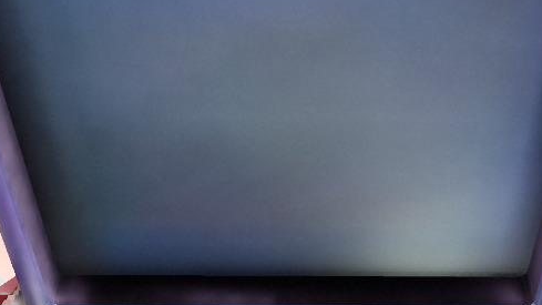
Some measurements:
- If I'm looking through this camera, how far away is point (418, 179)?
A) 0.079 m B) 0.052 m
- A
- Please give distance of point (163, 178) from point (374, 3).
A) 0.055 m B) 0.026 m
- B
- Give the depth of point (374, 3) relative to the camera.
A) 0.066 m B) 0.130 m
- A
